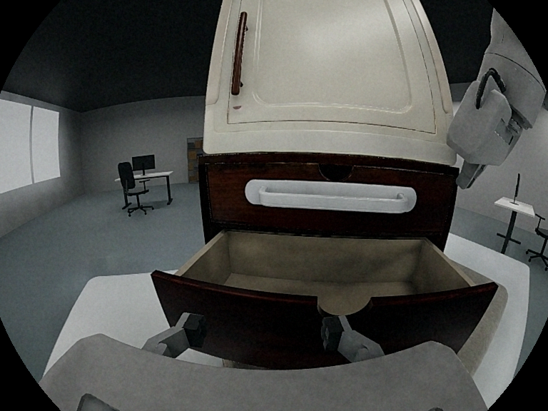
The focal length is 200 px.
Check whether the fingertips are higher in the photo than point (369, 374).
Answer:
yes
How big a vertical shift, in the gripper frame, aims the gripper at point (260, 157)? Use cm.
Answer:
up by 11.4
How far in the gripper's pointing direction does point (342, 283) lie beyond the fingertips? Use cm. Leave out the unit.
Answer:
15.3
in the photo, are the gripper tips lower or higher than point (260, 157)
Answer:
lower
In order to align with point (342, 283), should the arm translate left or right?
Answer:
right
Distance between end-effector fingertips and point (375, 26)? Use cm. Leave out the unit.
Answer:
37.6
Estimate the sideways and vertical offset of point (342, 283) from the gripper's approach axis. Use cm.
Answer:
right by 11.2 / down by 6.8
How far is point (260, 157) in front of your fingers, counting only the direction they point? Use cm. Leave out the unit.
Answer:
13.8
